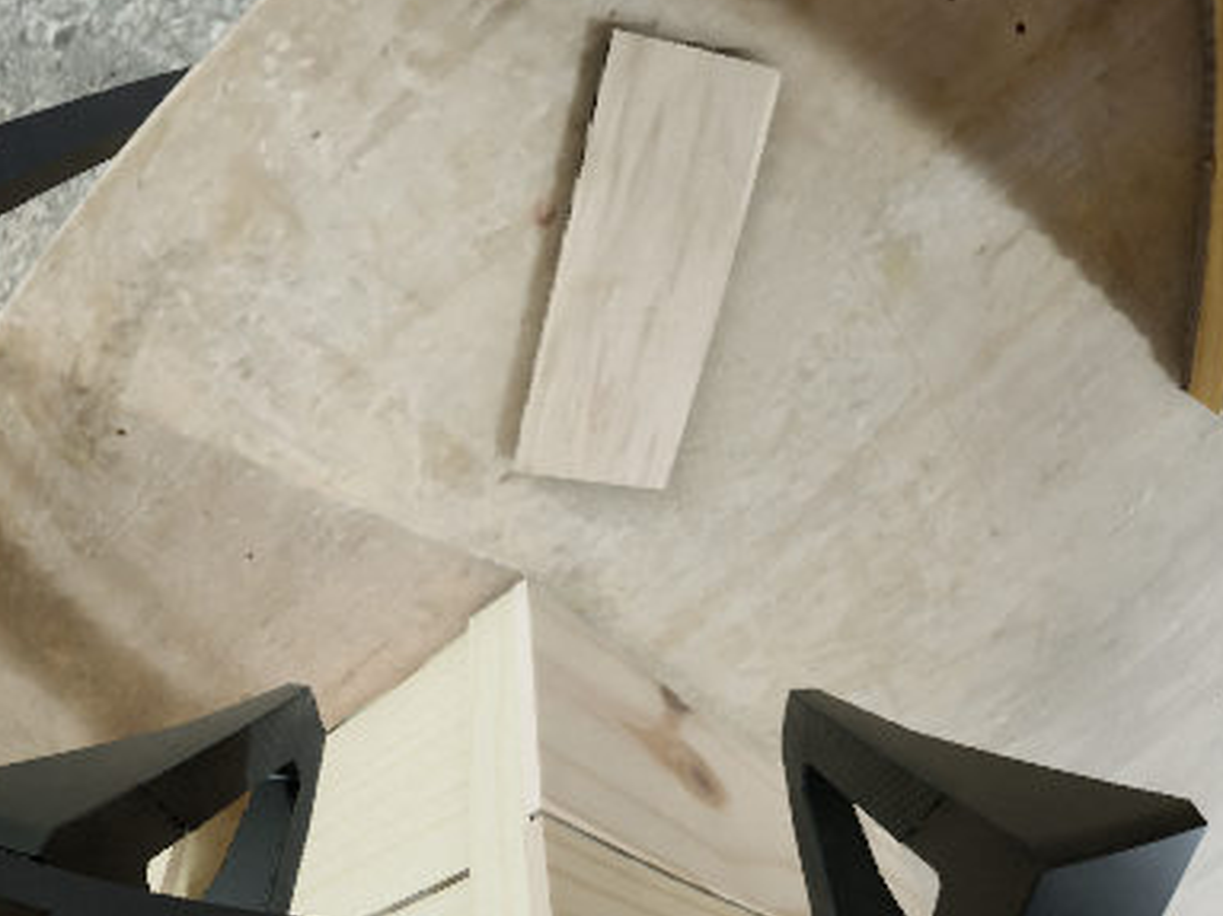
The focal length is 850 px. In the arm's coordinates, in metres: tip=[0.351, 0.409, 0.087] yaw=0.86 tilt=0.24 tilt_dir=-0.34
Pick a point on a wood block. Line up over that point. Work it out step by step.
Wood block: at (662, 106)
Where the gripper would land: (516, 331)
Offset right in the picture: about 0.047 m
Offset up in the picture: about 0.077 m
Picture right, in the arm's axes = (cos(yaw), sin(yaw)) = (cos(0.86), sin(0.86)) = (0.652, 0.758)
Picture up, in the arm's axes = (-sin(yaw), cos(yaw)) = (-0.758, 0.652)
Move = offset right * picture right + offset up * picture up = 0.047 * (0.652, 0.758) + 0.077 * (-0.758, 0.652) = (-0.028, 0.086) m
Goal = tip + move = (0.351, 0.409) + (-0.028, 0.086) = (0.323, 0.495) m
Distance to move = sqrt((-0.028)^2 + 0.086^2) = 0.090 m
Already lined up (within 0.02 m)? 0.090 >= 0.02, so no
